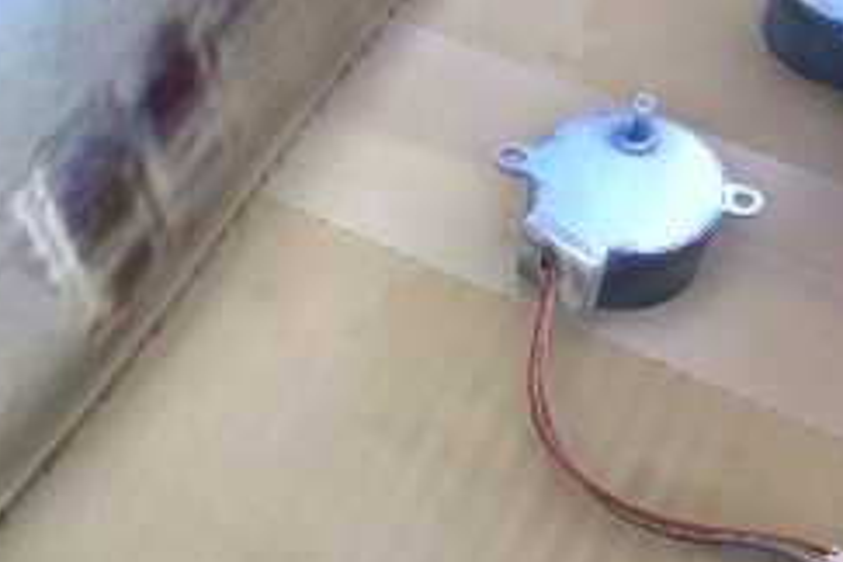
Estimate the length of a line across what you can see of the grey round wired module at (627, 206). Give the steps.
True size ≈ 4.1 cm
Edge pixels: (520, 244), (724, 173)
Size in pixels = √((724 − 520)² + (244 − 173)²) = 216 px
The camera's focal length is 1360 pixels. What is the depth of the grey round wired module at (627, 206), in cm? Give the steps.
Depth = focal length × true size ÷ size in pixels = 1360 × 4.1 ÷ 216 = 25.8 cm
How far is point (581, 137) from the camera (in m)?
0.260
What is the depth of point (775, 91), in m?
0.292
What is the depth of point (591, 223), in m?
0.248
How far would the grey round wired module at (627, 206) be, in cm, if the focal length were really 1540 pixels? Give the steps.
Depth = focal length × true size ÷ size in pixels = 1540 × 4.1 ÷ 216 = 29.2 cm
